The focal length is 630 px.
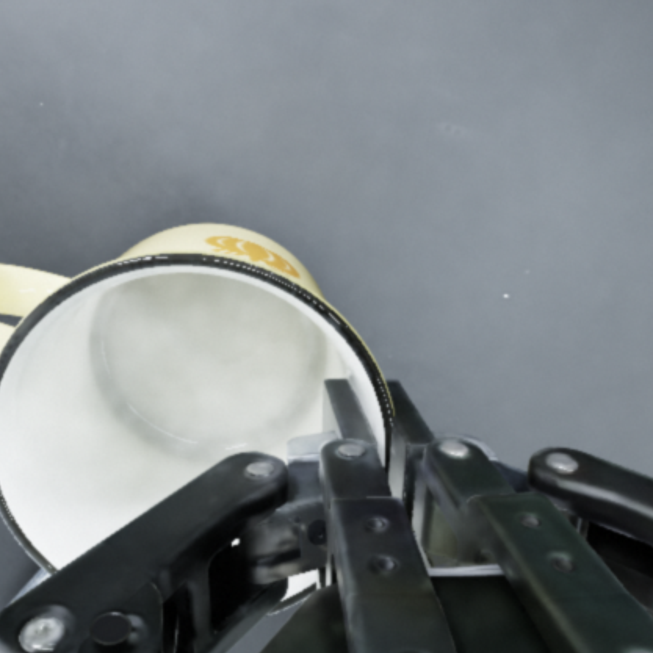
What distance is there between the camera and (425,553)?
0.419 ft

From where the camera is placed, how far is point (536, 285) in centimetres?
26.8

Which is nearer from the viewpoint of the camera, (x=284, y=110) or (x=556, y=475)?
(x=556, y=475)

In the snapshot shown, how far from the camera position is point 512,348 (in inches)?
10.78

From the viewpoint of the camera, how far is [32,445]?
6.01 inches

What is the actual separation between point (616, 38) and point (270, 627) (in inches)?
11.15

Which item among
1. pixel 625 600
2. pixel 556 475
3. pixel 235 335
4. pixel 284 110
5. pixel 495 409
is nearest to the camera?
pixel 625 600

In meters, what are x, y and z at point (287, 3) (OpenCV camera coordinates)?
(-0.015, -0.116, 0.227)

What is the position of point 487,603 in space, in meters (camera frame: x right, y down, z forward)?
(0.021, 0.038, 0.089)

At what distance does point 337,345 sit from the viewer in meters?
0.14

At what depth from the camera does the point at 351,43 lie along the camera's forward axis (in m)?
0.23

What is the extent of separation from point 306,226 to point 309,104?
0.04 meters

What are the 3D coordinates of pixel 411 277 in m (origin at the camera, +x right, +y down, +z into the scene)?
(0.033, -0.020, 0.260)

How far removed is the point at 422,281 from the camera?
261 millimetres

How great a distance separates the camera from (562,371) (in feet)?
0.92

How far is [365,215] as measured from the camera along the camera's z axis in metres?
0.25

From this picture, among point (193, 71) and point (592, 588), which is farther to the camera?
point (193, 71)

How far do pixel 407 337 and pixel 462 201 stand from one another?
5.8cm

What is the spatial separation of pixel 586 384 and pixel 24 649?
0.838ft

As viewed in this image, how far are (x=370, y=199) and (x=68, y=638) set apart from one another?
20.1cm

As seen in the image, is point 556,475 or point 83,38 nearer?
point 556,475

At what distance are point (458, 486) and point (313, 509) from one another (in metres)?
0.03

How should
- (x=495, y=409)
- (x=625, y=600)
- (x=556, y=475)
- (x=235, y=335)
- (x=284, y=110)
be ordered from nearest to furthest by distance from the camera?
(x=625, y=600) → (x=556, y=475) → (x=235, y=335) → (x=284, y=110) → (x=495, y=409)
